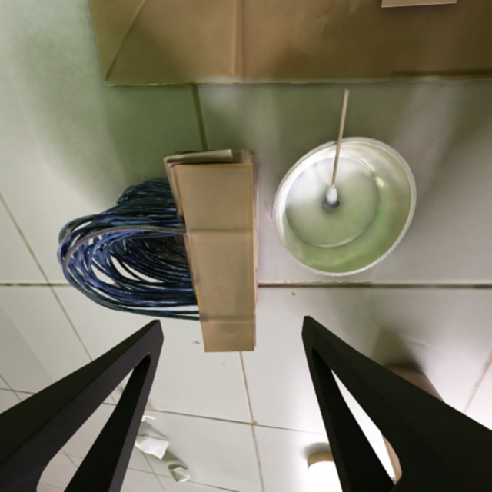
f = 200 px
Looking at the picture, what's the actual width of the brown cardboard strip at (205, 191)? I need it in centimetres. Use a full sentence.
A grasp on the brown cardboard strip at (205, 191) requires a jaw opening of about 4.5 cm.
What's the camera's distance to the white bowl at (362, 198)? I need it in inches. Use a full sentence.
The white bowl at (362, 198) is at a depth of 7.2 in.
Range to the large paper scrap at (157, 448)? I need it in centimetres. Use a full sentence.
The camera sees the large paper scrap at (157, 448) at a depth of 42.7 cm.
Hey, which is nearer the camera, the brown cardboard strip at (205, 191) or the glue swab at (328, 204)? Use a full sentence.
Looking at the brown cardboard strip at (205, 191) and the glue swab at (328, 204), the camera sits closer to the brown cardboard strip.
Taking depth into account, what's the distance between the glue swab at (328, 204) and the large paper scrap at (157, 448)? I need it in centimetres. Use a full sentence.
Going straight from the glue swab at (328, 204) to the large paper scrap at (157, 448) covers 59.6 cm.
